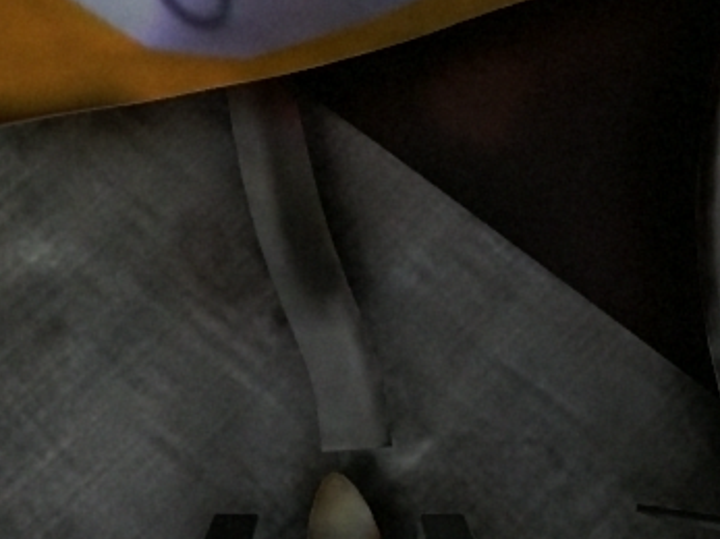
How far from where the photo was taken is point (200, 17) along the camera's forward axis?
83 millimetres

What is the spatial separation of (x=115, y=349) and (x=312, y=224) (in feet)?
0.137

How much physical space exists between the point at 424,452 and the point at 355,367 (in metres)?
0.019

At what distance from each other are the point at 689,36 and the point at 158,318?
0.372 ft

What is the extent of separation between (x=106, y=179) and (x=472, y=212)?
6.8cm

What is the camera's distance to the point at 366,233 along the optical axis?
111 mm

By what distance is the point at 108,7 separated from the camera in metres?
0.077

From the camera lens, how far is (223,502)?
109 millimetres

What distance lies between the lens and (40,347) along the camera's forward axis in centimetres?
10.9

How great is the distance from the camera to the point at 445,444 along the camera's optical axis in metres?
0.110

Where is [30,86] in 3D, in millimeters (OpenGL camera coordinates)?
(-47, 26, -84)

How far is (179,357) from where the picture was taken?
0.360 ft

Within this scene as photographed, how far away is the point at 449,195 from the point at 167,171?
5.3cm

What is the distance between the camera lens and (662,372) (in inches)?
4.39

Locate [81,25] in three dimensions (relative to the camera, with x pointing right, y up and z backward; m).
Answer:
(-0.037, 0.033, -0.078)

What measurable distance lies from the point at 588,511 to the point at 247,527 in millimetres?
57

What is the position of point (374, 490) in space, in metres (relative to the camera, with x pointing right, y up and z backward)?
(0.002, -0.037, -0.110)

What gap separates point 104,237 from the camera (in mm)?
110
